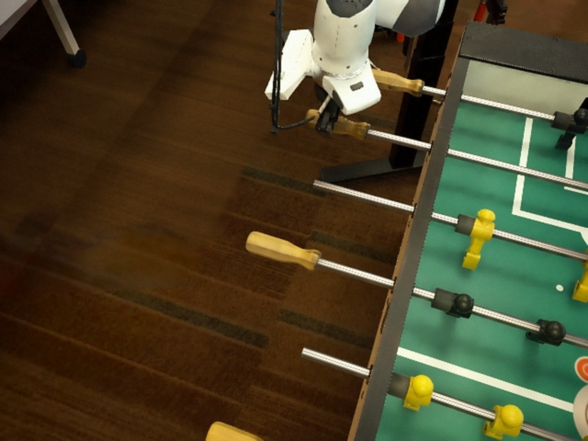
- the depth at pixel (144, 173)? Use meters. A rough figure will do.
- 2.0 meters
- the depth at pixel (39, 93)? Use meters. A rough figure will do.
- 2.2 meters
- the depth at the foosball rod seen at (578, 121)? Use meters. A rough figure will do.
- 1.0 meters
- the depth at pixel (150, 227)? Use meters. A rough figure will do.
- 1.8 meters
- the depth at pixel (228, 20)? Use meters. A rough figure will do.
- 2.4 meters
